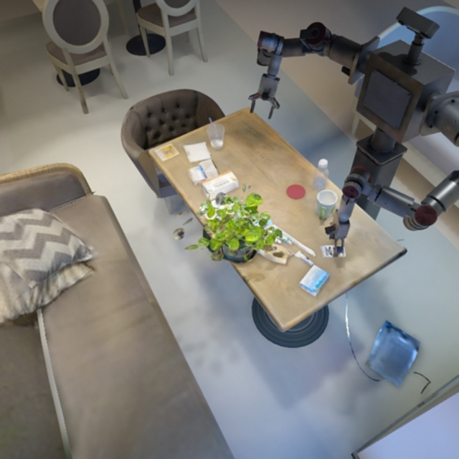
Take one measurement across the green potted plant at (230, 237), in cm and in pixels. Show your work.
True size ≈ 29.6 cm
Opposite edges: (208, 199), (244, 260)
Size in the image = √((244 − 208)² + (260 − 199)²) = 71 px
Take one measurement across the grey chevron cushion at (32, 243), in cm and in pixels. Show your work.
True size ≈ 37.8 cm
Opposite edges: (1, 215), (60, 268)
Size in the image = √((60 − 1)² + (268 − 215)²) = 79 px
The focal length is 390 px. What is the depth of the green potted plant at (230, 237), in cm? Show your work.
Depth = focal length × true size ÷ size in the image = 390 × 29.6 ÷ 71 = 162.6 cm
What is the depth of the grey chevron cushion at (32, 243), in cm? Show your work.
Depth = focal length × true size ÷ size in the image = 390 × 37.8 ÷ 79 = 186.6 cm
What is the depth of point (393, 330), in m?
2.126
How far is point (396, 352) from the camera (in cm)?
205.3
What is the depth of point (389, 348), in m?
2.068
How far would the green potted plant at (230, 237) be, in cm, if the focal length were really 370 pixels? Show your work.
Depth = focal length × true size ÷ size in the image = 370 × 29.6 ÷ 71 = 154.3 cm
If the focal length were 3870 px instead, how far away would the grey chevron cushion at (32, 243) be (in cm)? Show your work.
Depth = focal length × true size ÷ size in the image = 3870 × 37.8 ÷ 79 = 1851.7 cm
